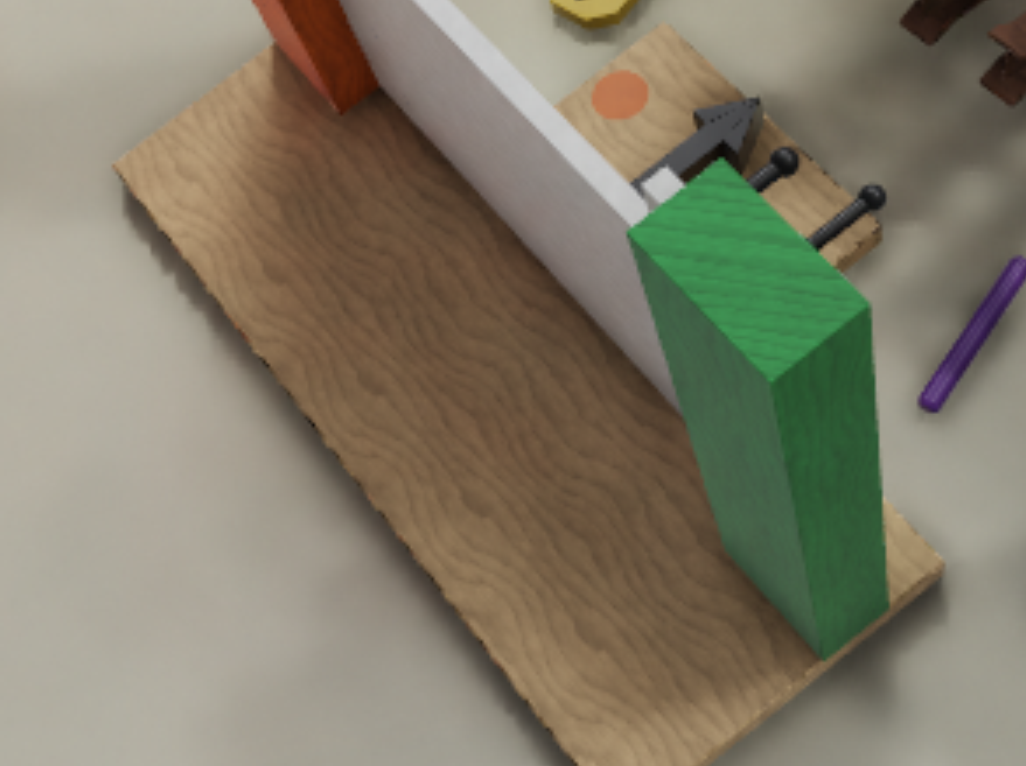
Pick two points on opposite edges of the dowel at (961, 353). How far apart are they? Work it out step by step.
Physical span ≈ 6.7 cm
Opposite edges: (924, 410), (1025, 258)
Span in the image = √((1025 − 924)² + (410 − 258)²) = 182 px
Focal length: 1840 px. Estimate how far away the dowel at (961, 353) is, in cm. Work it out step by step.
Distance = focal length × physical span / span in the image = 1840 × 6.7 / 182 = 67.7 cm
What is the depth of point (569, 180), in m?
0.538
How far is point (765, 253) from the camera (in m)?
0.405
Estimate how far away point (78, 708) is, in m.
0.665
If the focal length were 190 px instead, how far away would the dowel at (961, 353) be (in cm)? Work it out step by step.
Distance = focal length × physical span / span in the image = 190 × 6.7 / 182 = 7.0 cm
